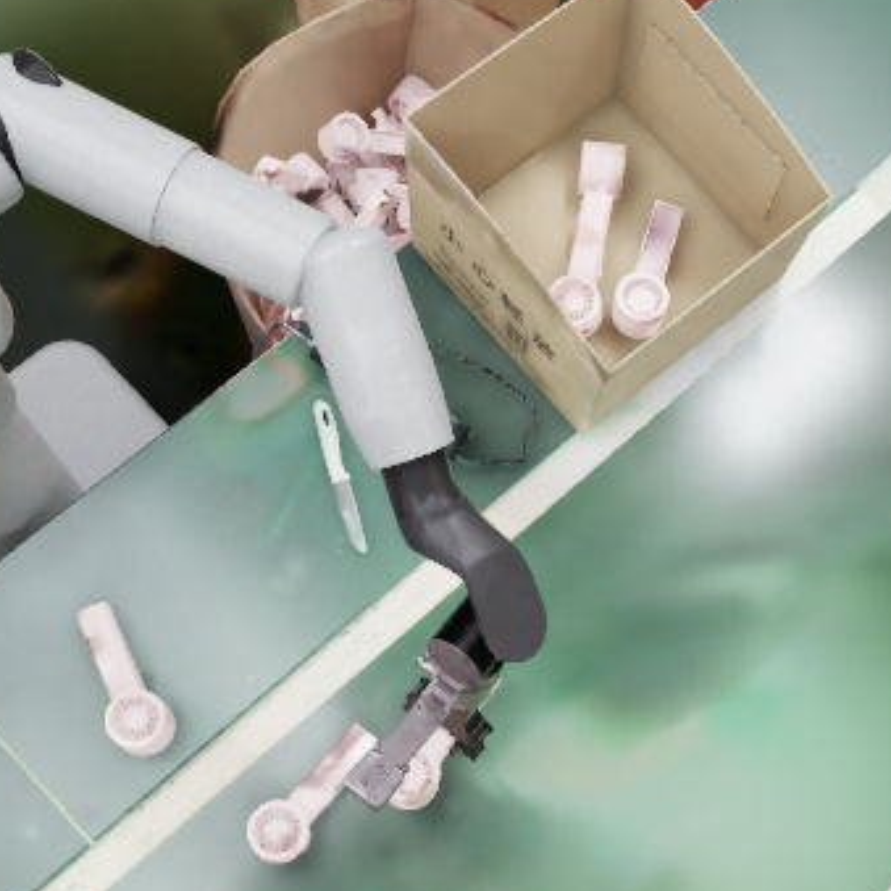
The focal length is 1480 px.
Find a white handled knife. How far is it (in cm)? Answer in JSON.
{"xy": [337, 466], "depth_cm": 164.3}
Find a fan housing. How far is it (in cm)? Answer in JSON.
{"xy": [645, 295], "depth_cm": 169.5}
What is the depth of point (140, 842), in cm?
152.8
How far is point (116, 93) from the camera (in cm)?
252.2
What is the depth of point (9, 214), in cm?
244.6
